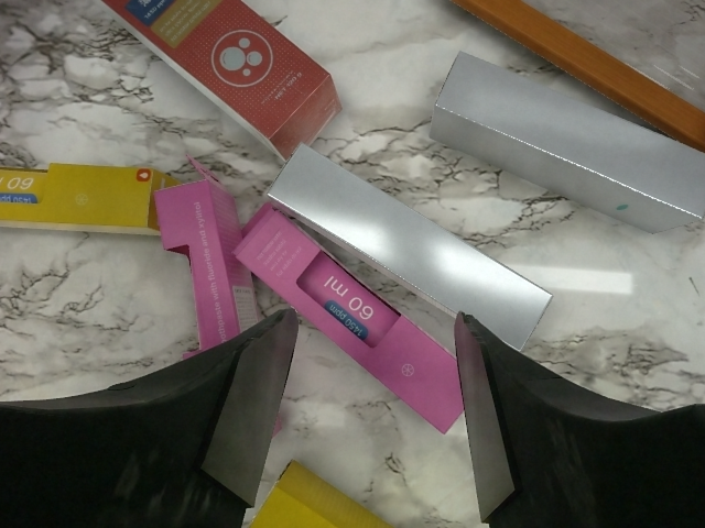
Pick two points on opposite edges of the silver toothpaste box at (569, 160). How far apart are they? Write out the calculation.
Actual size ≈ 5.7 cm
Edge pixels: (556, 193), (592, 106)
Size in the image = √((592 - 556)² + (193 - 106)²) = 94 px
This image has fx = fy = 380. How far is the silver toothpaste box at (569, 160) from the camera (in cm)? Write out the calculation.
Distance = focal length × actual size / size in the image = 380 × 5.7 / 94 = 23.0 cm
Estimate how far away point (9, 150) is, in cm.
25.8
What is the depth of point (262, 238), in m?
0.220
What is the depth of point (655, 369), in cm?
24.8
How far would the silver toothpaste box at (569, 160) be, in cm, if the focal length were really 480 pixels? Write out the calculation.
Distance = focal length × actual size / size in the image = 480 × 5.7 / 94 = 29.1 cm
